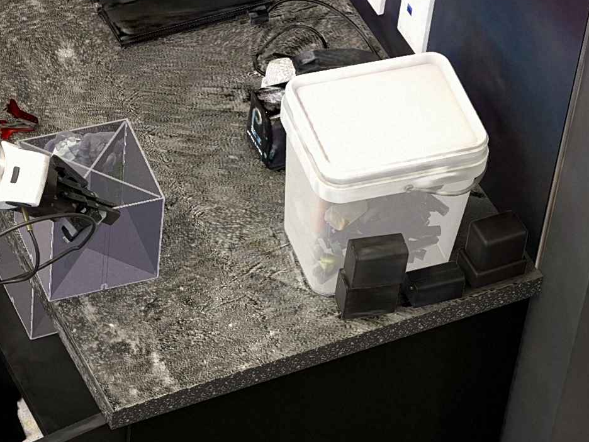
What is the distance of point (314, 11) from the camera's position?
171.57 inches

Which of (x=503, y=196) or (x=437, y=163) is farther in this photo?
(x=503, y=196)

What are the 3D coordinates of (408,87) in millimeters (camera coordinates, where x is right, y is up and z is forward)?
(148, 172, 3916)

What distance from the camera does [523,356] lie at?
4171mm

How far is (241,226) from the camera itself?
405.5cm

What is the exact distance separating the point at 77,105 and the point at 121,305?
0.371 meters

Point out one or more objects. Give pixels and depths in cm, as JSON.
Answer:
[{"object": "black cable connector", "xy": [256, 17], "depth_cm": 429.1}]

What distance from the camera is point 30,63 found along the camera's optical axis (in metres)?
4.233

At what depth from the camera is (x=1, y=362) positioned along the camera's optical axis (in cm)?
467.6

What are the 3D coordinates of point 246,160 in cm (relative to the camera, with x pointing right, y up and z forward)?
(-6.5, 8.3, 414.1)

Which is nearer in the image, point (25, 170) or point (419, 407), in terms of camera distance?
point (25, 170)

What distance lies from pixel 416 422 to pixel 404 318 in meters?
0.259

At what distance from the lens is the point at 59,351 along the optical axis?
14.350 feet

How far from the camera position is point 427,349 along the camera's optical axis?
406.5 cm

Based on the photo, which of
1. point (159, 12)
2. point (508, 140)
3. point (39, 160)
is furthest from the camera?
point (159, 12)

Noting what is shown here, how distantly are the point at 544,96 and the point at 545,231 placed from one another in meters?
0.201

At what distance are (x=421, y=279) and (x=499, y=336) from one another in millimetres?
210

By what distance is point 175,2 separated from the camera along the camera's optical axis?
431.9 cm
